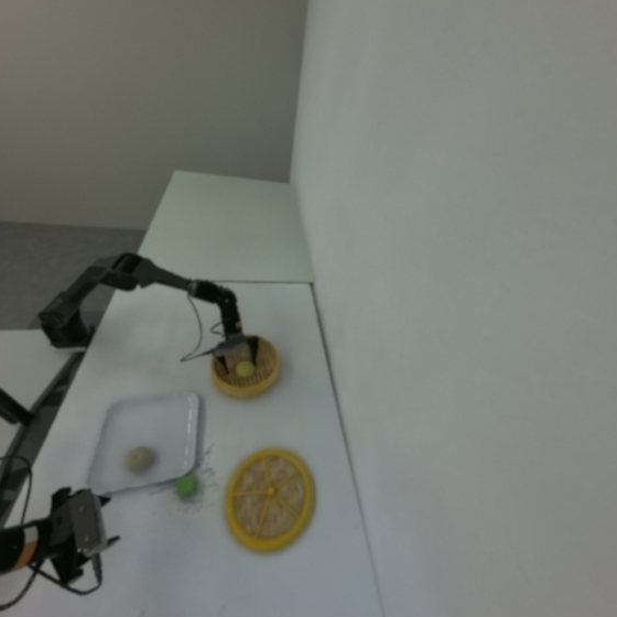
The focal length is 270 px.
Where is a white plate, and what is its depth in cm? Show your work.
Pixel: (121, 430)
Edges: (136, 398), (147, 484)
Apparent size = √((147 - 136)² + (484 - 398)²) = 87 px
Actual size ≈ 23.1 cm
Depth = focal length · actual size / apparent size = 270 · 23.1 / 87 = 71.7 cm
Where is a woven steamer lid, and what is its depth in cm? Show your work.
Pixel: (256, 493)
Edges: (225, 500), (312, 500)
Apparent size = 312 - 225 = 87 px
Actual size ≈ 21.2 cm
Depth = focal length · actual size / apparent size = 270 · 21.2 / 87 = 65.8 cm
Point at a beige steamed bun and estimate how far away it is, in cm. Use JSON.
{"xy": [136, 455], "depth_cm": 65.9}
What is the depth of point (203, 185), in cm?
184.7
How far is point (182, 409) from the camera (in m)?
0.79
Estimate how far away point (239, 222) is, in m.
1.61
